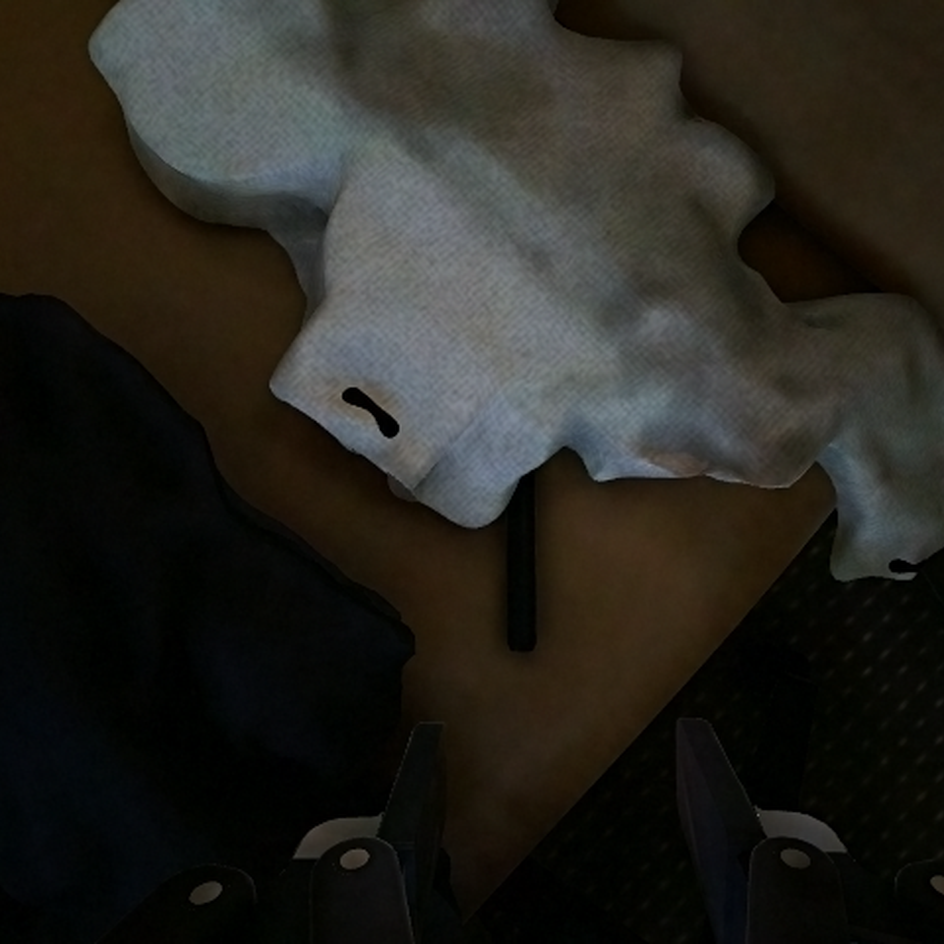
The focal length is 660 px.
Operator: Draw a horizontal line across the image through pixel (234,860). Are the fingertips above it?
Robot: Yes
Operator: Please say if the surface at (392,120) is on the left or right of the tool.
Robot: Left
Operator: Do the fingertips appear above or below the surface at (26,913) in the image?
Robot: Above
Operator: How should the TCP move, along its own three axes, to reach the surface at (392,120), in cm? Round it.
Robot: 5 cm to the left; 16 cm up; 10 cm forward
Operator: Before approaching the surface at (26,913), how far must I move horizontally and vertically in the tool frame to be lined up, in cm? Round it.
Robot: 15 cm to the left; 7 cm down
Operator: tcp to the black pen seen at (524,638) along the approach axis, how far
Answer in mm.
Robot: 95 mm
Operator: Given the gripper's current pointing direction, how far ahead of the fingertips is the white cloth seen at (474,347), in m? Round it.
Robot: 0.09 m
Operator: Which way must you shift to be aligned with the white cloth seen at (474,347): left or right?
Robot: Left
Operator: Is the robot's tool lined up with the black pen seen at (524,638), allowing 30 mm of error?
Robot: Yes
